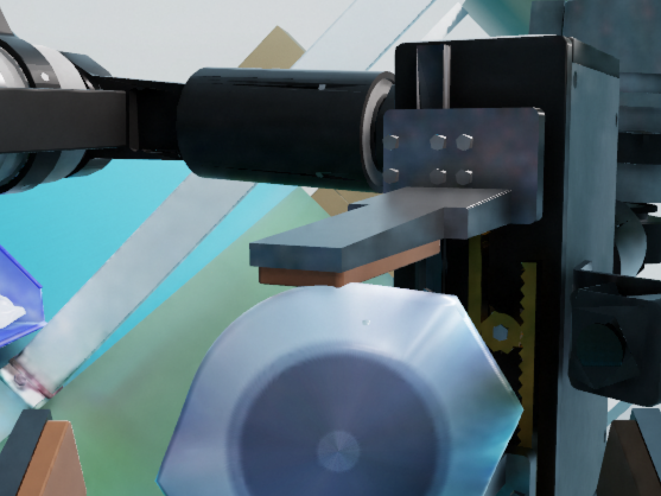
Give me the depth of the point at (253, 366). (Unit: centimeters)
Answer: 13.4 cm
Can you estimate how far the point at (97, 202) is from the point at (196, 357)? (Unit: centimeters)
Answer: 25.6 cm
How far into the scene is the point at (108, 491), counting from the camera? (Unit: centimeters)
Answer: 63.3 cm
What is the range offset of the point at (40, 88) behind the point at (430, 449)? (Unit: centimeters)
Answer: 32.4 cm
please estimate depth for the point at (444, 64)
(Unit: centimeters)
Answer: 21.6 cm
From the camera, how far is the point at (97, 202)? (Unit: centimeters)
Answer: 107.6 cm
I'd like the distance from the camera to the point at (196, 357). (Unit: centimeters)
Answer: 94.6 cm
